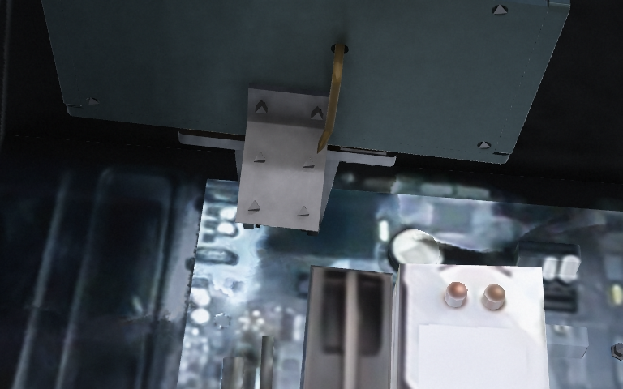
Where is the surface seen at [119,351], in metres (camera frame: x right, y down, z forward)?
(-0.075, 0.062, 0.442)

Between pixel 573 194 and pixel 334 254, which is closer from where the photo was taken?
pixel 334 254

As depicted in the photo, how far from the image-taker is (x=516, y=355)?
30.7 cm

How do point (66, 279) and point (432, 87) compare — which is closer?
point (432, 87)

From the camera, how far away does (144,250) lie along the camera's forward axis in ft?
1.540

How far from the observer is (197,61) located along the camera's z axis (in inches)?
13.72

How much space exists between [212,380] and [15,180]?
0.436 ft

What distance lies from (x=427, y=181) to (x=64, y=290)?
0.533 feet

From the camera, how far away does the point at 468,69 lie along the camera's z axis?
1.114 ft

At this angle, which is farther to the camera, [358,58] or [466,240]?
[466,240]

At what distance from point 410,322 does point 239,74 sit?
3.84 inches

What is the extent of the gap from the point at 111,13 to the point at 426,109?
0.337ft

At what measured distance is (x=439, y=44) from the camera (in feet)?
1.086

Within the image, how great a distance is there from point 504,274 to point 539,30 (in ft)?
0.230

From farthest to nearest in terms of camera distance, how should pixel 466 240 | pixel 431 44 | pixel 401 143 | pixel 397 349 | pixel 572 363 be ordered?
pixel 466 240 > pixel 572 363 > pixel 401 143 > pixel 431 44 > pixel 397 349

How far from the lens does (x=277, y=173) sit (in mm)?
368

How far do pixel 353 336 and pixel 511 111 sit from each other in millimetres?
94

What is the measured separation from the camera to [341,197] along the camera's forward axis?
478 millimetres

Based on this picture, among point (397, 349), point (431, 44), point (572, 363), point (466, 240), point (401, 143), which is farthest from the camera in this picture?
point (466, 240)

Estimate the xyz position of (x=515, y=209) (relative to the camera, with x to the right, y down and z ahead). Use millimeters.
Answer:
(87, 6, 479)

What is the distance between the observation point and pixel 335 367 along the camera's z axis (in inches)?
12.13

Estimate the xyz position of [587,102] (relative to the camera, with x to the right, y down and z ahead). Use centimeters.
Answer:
(11.2, -3.7, 45.9)

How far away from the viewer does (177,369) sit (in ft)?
1.440
